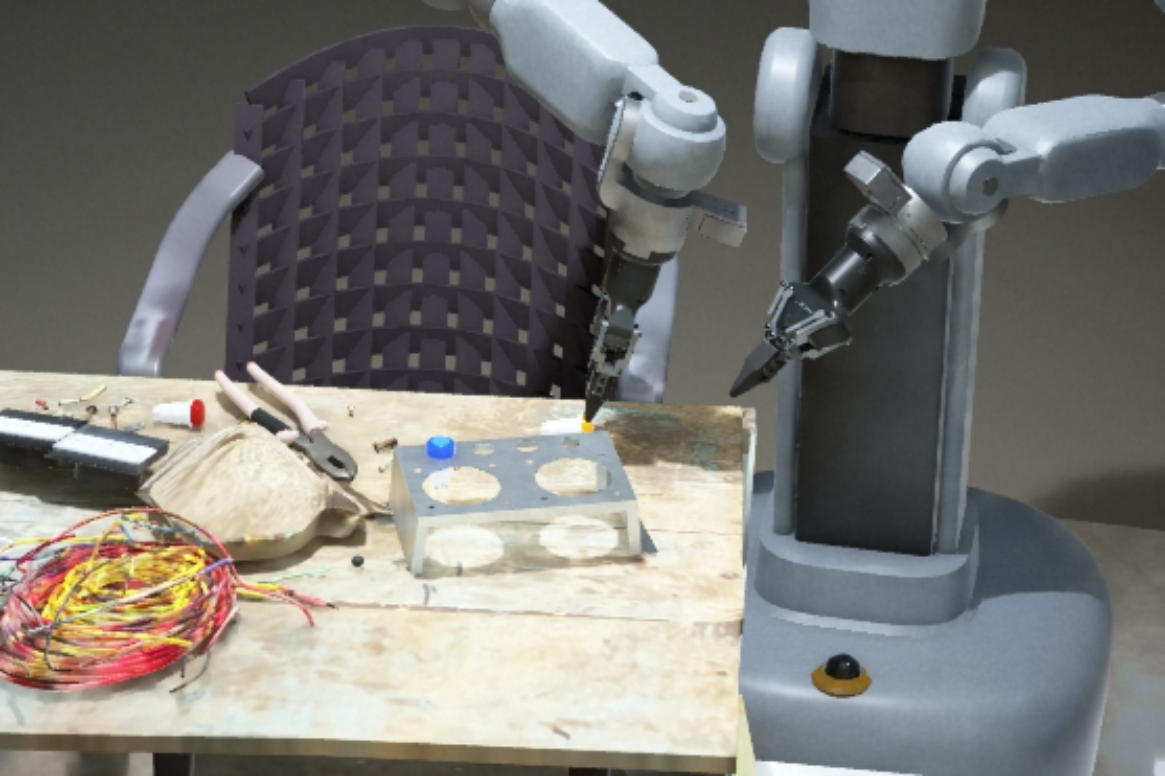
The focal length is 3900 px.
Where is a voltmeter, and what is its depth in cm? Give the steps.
Pixel: (116, 452)
Endpoints: (52, 447), (148, 466)
Size in the image = sqrt((148 - 52)**2 + (466 - 447)**2) = 98 px
Physical size ~ 9.2 cm
Depth = focal length * physical size / size in the image = 3900 * 9.2 / 98 = 366.1 cm
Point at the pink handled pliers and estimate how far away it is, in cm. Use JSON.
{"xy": [316, 442], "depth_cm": 377.0}
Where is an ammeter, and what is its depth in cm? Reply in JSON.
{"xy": [28, 450], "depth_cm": 369.4}
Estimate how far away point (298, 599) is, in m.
3.539
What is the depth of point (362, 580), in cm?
357.0
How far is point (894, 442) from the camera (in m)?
4.282
